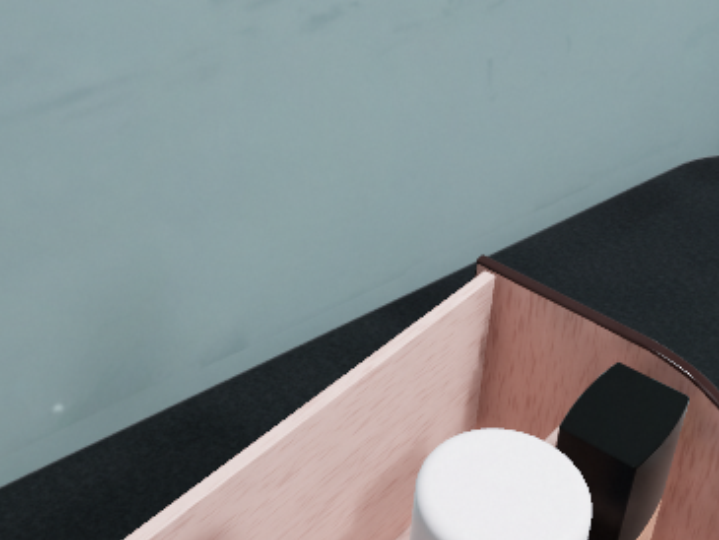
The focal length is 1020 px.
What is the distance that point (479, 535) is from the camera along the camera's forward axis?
197 mm

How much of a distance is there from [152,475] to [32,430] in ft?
0.193

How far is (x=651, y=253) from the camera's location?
0.611 m

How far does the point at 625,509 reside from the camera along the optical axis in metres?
0.282

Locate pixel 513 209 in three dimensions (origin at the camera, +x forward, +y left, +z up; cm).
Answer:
(62.5, -9.5, 3.7)

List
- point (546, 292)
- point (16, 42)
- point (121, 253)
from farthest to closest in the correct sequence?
point (121, 253)
point (16, 42)
point (546, 292)

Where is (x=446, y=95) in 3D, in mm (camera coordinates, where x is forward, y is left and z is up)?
(533, -46, 92)

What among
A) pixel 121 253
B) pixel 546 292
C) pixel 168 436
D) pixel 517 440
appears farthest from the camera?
pixel 168 436

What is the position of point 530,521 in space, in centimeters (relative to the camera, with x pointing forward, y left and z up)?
(19.9, -3.3, -4.8)

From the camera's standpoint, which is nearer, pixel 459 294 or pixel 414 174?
pixel 459 294

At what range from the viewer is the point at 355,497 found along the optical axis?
1.121ft

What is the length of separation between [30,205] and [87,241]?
0.110 ft

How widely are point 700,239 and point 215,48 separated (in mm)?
344

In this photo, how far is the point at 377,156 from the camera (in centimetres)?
52.3

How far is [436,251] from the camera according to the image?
59.6 centimetres

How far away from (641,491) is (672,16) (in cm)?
43.0

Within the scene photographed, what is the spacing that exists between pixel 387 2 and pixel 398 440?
0.726 feet

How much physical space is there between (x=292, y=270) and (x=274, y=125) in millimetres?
88

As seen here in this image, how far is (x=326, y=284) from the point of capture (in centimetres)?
54.8

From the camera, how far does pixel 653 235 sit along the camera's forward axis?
627 millimetres

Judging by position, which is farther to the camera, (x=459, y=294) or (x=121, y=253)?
(x=121, y=253)

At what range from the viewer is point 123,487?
456mm

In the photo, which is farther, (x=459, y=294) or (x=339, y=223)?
(x=339, y=223)
